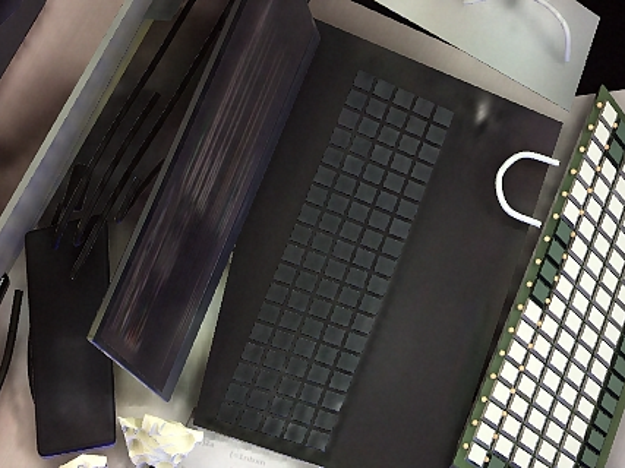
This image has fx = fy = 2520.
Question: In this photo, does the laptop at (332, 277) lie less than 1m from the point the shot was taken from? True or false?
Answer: False

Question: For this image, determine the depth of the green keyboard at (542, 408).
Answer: 2.13m, roughly.

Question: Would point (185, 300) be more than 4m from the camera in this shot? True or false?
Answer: False

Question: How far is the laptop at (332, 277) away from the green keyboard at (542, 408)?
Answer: ~0.21m

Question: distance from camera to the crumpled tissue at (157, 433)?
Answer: The depth is 2.08m.

